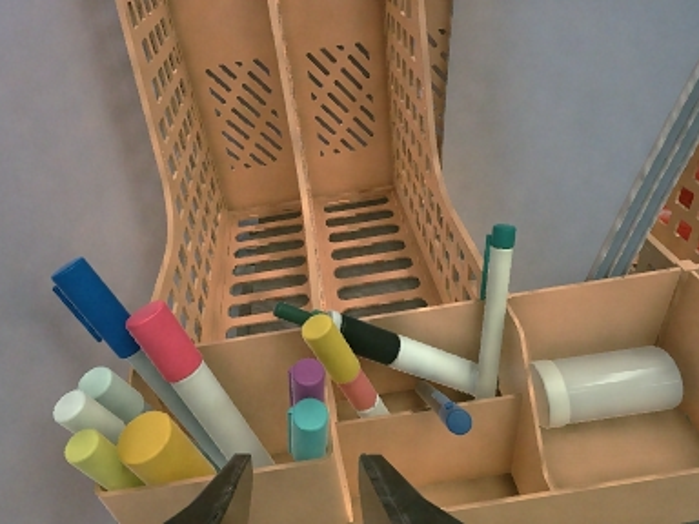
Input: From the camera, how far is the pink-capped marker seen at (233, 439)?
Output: 0.215 metres.
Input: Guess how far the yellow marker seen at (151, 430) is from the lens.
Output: 0.164 metres.
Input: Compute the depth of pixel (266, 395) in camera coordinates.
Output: 0.238 metres.
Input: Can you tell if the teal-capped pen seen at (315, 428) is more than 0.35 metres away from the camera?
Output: No.
